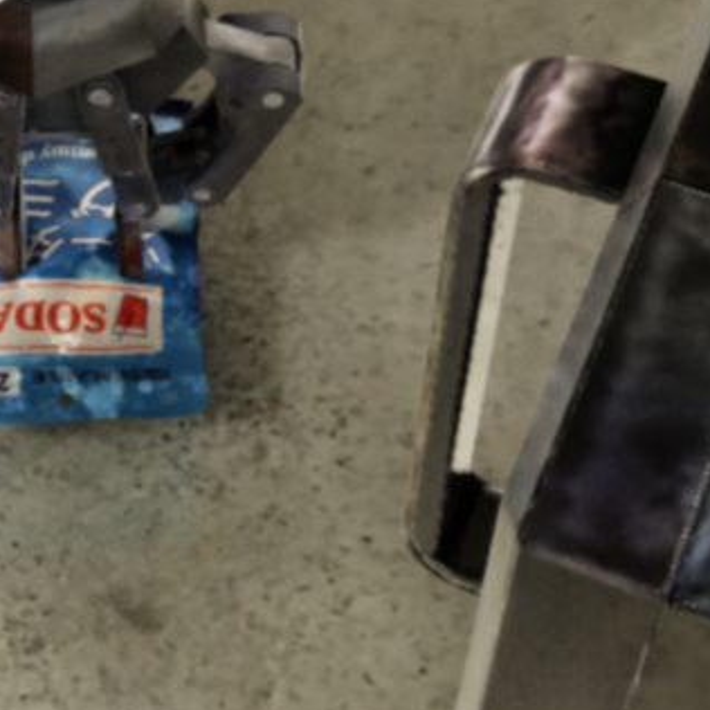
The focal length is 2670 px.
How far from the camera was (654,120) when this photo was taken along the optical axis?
1.857 ft

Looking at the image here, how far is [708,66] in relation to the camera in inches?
21.68

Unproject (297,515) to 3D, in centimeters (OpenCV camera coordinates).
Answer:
(-1.7, 4.9, 80.8)

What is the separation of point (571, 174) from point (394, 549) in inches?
10.16

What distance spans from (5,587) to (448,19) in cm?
25.8

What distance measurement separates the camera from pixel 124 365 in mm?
788

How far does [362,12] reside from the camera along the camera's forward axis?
91.1 cm

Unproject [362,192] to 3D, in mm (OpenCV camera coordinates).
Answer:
(2, -53, 872)

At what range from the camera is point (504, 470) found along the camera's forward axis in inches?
32.28

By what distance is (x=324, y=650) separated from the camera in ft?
2.574

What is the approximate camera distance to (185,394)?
783mm

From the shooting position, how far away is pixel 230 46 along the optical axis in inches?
28.42

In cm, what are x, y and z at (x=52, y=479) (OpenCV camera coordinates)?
(-9.2, 3.8, 81.0)

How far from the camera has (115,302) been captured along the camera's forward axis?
31.33 inches
